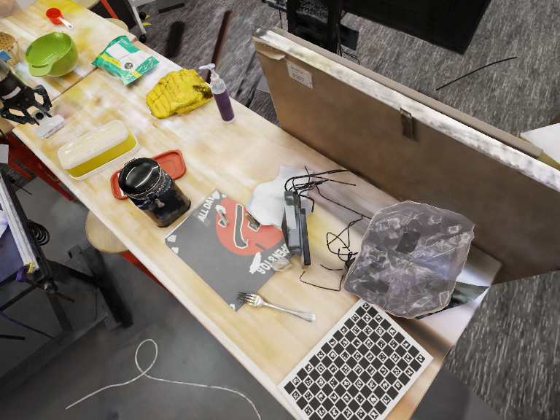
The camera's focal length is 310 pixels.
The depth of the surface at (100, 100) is 46 inches.
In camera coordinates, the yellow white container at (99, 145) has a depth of 39 inches.
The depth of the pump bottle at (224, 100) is 39 inches.
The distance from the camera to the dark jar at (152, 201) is 32 inches.
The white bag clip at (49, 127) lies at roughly 37 inches from the camera.
